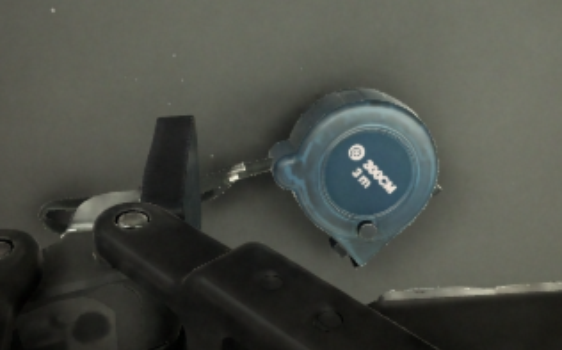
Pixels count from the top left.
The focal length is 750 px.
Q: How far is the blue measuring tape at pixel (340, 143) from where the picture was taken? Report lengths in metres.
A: 0.292 meters
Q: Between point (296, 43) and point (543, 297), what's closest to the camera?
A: point (543, 297)
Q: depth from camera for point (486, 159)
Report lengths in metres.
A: 0.343 meters
